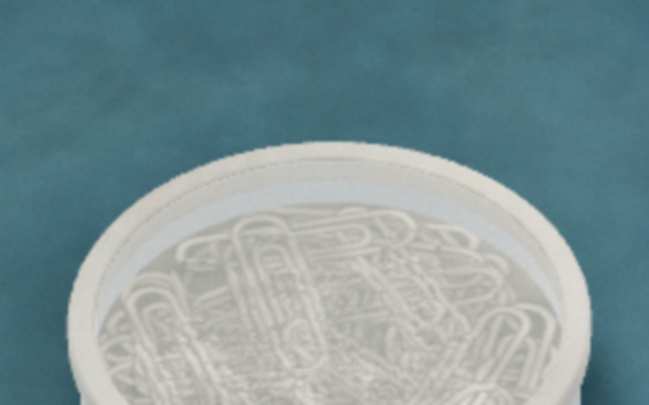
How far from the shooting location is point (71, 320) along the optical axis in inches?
24.04

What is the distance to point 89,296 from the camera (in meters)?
0.61

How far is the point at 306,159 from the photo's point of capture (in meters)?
0.63

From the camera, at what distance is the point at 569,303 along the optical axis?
2.006ft

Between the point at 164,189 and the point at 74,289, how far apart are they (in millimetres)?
20

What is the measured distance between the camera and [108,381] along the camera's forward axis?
603mm

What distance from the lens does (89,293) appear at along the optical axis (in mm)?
614

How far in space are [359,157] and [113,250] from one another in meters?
0.03

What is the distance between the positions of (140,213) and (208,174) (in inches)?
0.40

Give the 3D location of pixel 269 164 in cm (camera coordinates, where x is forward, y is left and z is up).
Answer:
(63.1, 0.6, 0.4)

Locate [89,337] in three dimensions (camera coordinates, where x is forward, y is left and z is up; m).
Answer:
(0.608, 0.027, -0.015)

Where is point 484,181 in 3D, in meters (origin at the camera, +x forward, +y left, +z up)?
(0.627, -0.019, 0.002)

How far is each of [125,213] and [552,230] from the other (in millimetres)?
49

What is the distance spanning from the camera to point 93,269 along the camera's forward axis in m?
0.62

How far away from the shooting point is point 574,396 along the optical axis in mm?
605

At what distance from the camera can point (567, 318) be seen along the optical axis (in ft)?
2.00
